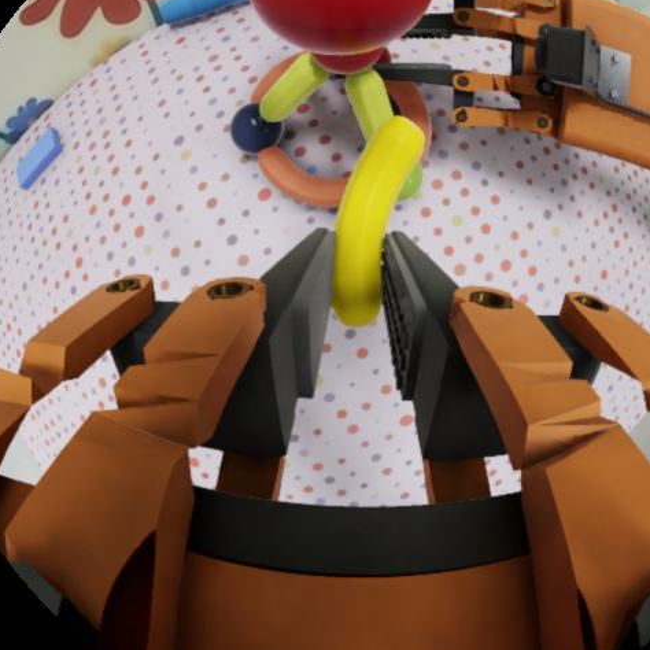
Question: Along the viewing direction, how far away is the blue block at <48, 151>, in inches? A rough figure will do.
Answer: 7 in

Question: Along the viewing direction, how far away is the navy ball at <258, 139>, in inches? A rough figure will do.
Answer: 6 in

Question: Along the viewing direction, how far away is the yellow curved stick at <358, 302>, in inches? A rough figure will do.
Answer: 4 in

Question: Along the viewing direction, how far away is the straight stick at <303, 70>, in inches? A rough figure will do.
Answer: 4 in

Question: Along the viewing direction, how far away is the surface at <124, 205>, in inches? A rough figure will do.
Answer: 8 in

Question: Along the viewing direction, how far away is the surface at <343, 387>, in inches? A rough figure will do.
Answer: 8 in

